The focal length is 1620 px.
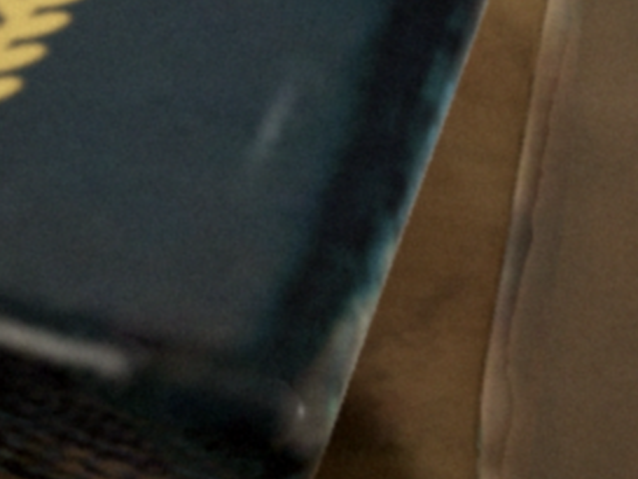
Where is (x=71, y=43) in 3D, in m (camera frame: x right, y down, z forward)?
(-0.031, -0.024, 0.203)

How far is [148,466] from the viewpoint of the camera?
191 mm

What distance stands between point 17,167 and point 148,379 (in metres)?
0.031

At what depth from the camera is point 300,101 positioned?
204mm

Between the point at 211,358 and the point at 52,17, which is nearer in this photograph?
the point at 211,358

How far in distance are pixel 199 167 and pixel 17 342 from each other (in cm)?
3.1

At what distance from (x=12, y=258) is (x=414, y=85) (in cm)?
5.8

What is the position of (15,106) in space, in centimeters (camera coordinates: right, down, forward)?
(-3.6, -1.6, 19.6)

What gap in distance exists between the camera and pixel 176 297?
185 millimetres

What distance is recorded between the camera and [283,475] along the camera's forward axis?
185 mm

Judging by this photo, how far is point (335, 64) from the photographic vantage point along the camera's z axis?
0.209m

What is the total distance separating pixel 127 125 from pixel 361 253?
0.106 ft

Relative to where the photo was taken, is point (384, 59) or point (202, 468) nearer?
point (202, 468)

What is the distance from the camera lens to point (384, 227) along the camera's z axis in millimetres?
198

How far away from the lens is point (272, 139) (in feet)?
0.656

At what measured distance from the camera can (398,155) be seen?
204 millimetres
